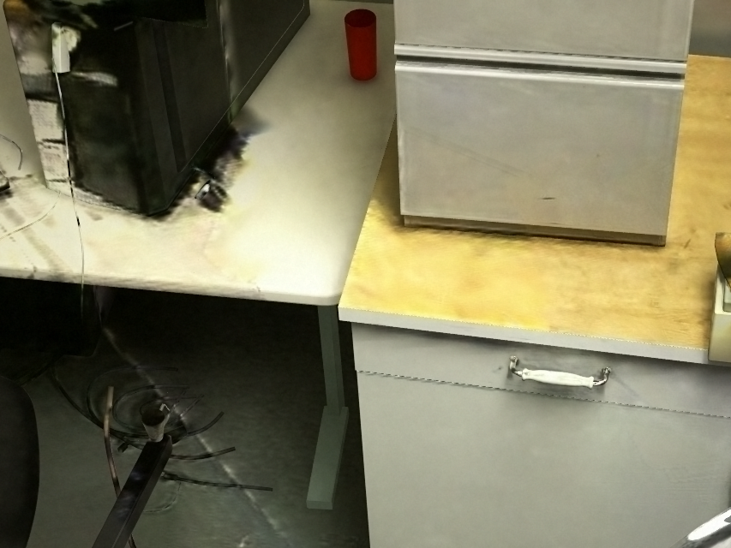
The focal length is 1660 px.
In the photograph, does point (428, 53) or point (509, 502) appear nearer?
point (428, 53)

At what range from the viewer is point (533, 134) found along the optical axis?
2.247m

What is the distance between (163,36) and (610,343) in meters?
0.851

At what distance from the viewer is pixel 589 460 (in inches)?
98.34

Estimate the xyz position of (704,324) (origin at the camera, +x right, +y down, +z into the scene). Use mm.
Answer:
(463, 69, 2280)

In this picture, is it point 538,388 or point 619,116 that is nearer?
point 619,116

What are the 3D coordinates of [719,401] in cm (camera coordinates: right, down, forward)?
(49.7, 17.9, 234.3)

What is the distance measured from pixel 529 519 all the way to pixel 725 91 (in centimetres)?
74.4

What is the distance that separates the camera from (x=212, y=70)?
2766mm

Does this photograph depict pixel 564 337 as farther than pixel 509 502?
No

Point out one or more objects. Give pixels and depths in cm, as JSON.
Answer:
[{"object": "red tumbler", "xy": [362, 61], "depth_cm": 294.3}]

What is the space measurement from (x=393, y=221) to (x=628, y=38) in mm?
499

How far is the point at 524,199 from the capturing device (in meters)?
2.334

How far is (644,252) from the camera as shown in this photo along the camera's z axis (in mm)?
2384

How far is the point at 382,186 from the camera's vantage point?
251.1 cm

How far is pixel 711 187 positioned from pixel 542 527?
0.603 metres

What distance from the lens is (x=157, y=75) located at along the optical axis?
2.607 m

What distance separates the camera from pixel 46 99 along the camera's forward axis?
8.685 ft
